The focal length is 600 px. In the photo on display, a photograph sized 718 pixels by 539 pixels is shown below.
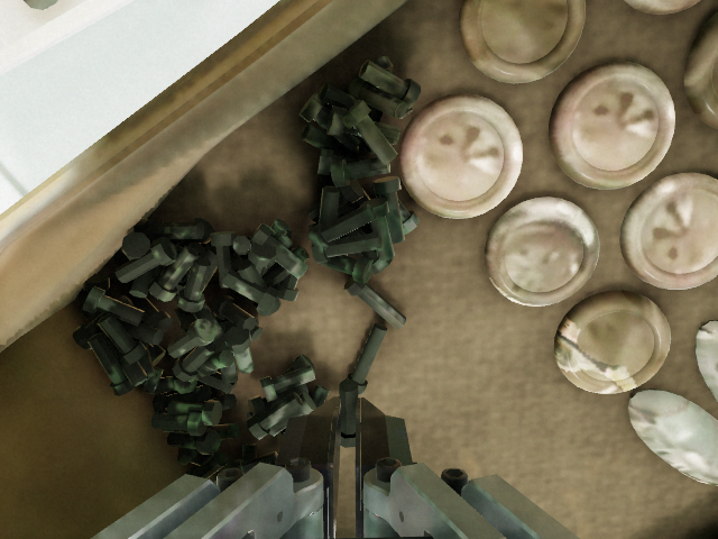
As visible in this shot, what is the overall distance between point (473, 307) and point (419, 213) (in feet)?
0.142

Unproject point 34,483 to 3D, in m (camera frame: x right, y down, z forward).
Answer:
(-0.093, 0.061, 0.171)

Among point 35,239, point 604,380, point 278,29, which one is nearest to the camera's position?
point 278,29

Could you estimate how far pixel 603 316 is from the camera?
0.229 meters

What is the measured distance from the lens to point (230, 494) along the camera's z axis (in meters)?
0.100

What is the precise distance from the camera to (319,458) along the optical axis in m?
0.130

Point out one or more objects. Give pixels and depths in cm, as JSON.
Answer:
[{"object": "round disc", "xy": [535, 236], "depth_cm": 21.8}]

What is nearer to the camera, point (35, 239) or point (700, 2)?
point (35, 239)

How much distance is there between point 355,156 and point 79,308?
123mm

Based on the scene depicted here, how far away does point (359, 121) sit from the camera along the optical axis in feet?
0.593

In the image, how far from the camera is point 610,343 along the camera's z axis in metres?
0.231

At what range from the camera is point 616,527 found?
26.7 cm

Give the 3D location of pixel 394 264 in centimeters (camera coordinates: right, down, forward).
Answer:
(1.3, -0.2, 22.8)

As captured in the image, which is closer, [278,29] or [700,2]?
[278,29]

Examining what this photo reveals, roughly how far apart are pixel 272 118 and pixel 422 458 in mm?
152

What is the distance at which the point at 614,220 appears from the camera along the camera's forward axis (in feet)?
0.729

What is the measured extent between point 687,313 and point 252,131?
18.0cm

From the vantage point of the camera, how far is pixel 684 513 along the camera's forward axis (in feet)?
0.868
